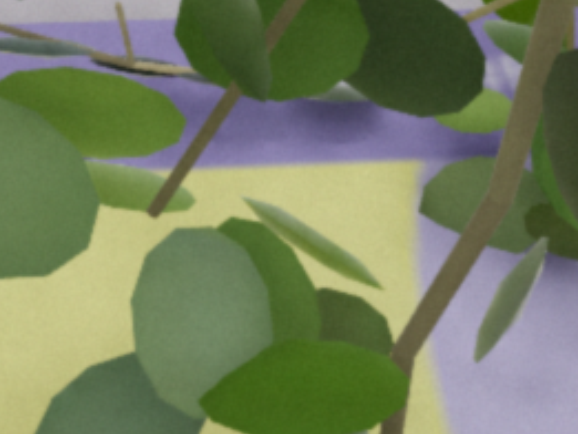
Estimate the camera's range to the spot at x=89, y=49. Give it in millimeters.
Roughly 170 mm.

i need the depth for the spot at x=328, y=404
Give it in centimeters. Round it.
Roughly 7 cm.

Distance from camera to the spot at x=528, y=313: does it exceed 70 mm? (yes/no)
Yes.

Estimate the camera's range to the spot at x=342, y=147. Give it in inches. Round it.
Roughly 7 in.

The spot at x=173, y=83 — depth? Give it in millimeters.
Roughly 187 mm.

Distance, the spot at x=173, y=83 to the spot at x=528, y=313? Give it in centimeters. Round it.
Roughly 7 cm.

